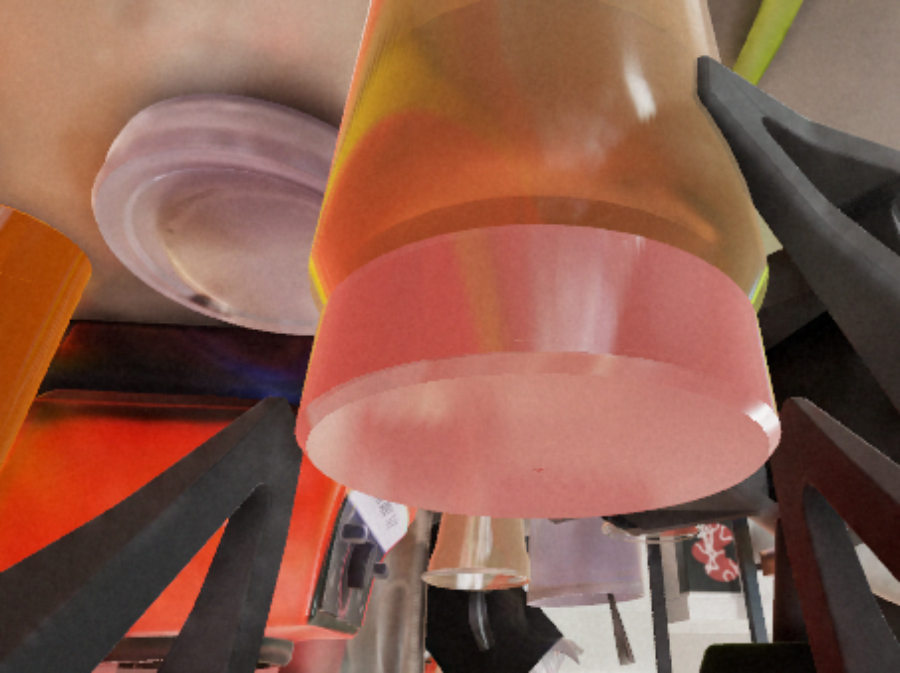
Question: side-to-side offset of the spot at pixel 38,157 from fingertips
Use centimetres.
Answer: Left by 20.1 cm

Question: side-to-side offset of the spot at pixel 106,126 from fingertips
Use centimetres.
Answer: Left by 16.3 cm

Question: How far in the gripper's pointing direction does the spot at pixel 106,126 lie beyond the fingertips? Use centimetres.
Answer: ~14.9 cm

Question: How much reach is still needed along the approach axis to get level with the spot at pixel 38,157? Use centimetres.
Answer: ~15.5 cm

